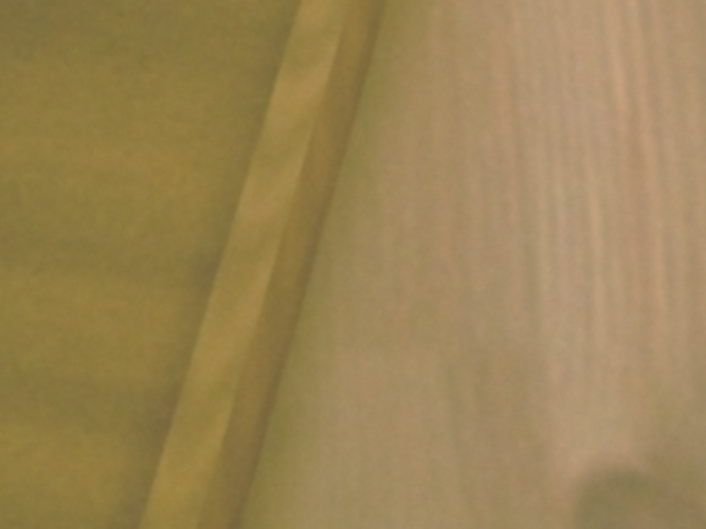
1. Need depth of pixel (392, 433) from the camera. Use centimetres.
Pixel (392, 433) sits about 58.8 cm away.
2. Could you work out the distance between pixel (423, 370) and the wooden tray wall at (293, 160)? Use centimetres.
About 3.9 cm.
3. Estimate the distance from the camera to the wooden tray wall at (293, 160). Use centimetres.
Somewhere near 59.7 cm.
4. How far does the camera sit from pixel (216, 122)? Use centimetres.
63.0 cm, roughly.
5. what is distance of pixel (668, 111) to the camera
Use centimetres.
About 64.1 cm.
